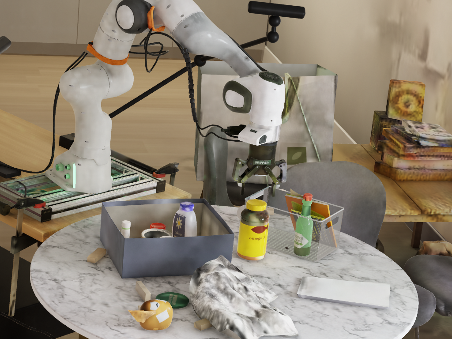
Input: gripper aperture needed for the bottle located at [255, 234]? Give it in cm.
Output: 8
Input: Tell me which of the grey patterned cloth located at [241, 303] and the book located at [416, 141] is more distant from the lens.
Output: book
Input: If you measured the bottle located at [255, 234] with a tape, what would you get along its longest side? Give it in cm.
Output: 14
